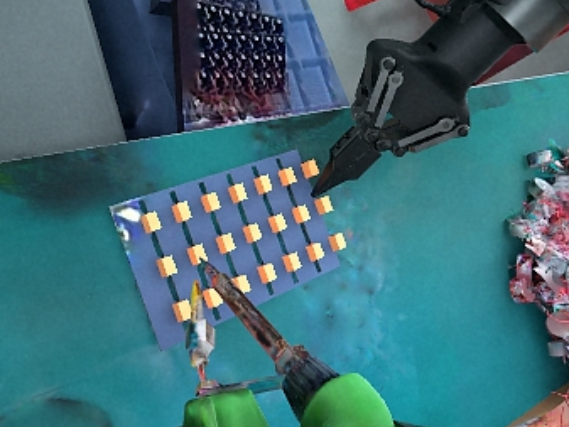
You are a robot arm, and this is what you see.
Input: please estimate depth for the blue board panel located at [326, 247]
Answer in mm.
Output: 519
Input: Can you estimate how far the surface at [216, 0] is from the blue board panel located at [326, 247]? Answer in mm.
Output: 646
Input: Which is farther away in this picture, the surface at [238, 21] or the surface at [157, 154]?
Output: surface at [238, 21]
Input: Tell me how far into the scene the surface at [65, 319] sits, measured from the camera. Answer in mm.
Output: 393
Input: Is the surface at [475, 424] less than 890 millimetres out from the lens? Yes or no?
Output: Yes.
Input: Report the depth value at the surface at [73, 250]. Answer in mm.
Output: 404
